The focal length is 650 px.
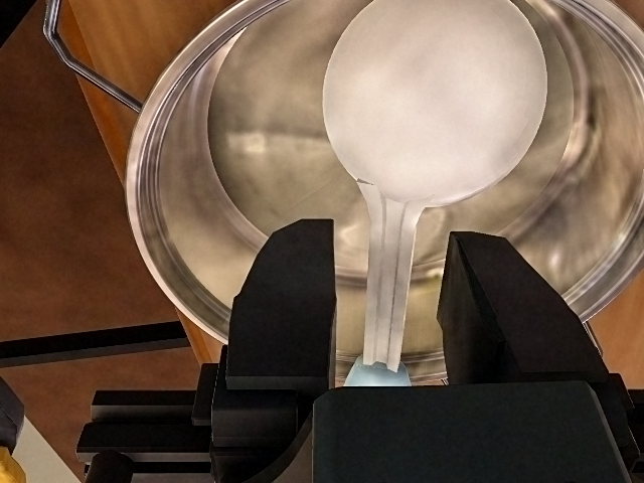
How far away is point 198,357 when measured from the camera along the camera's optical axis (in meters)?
0.203

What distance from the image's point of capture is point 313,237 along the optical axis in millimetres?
122

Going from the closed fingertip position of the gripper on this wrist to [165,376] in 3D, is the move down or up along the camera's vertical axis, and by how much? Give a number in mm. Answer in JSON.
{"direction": "down", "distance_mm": 276}

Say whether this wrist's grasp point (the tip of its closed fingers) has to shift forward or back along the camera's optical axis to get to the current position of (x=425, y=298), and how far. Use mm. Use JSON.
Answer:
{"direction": "forward", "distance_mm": 33}

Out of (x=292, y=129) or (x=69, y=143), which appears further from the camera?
(x=69, y=143)

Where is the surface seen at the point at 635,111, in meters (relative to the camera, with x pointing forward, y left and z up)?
(0.117, -0.056, 0.023)

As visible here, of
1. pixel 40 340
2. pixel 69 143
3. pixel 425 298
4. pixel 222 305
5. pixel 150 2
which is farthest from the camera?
pixel 69 143

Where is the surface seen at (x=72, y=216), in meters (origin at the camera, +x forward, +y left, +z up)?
(1.055, 0.403, 0.040)

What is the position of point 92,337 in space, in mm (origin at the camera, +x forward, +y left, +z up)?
(836, 295, -123)

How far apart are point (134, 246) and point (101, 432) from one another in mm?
1043

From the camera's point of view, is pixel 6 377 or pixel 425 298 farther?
pixel 6 377

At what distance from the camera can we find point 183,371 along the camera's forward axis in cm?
134.3

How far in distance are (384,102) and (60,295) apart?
118.6cm

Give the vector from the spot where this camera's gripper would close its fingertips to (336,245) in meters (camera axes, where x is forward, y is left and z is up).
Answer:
(0.030, 0.010, 0.004)

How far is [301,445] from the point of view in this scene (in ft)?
0.218

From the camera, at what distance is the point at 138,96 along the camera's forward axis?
13.7 cm

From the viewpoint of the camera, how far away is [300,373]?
90mm

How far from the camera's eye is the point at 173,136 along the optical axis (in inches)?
5.08

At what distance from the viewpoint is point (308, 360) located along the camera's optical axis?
0.301ft

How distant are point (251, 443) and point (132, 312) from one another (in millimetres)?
1182

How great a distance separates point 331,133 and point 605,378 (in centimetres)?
5.9

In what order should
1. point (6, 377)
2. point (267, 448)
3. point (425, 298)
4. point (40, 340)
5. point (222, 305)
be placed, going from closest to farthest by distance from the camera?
point (267, 448) → point (222, 305) → point (425, 298) → point (40, 340) → point (6, 377)

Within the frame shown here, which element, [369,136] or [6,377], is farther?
[6,377]

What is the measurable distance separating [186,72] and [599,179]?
3.53 inches

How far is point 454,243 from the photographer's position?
0.411 ft

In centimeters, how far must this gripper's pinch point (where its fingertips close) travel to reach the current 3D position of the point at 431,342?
3.3

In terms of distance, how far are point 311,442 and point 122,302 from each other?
3.910ft
